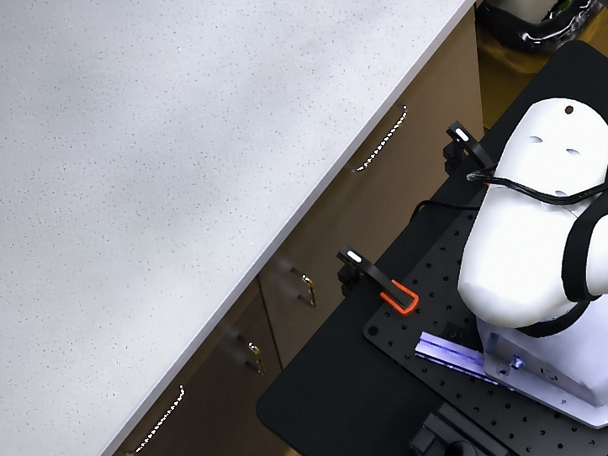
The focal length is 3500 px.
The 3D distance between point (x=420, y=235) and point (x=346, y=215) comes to 0.9 ft.
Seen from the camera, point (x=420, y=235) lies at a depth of 13.4 ft.
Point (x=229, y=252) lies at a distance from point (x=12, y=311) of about 0.8 ft.
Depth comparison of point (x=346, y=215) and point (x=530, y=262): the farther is point (x=346, y=215).
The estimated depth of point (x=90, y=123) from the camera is 13.4 ft.
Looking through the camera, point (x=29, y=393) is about 13.0 ft away.
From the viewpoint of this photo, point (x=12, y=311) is 13.1 ft away.
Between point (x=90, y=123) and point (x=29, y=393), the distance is 1.1 ft.
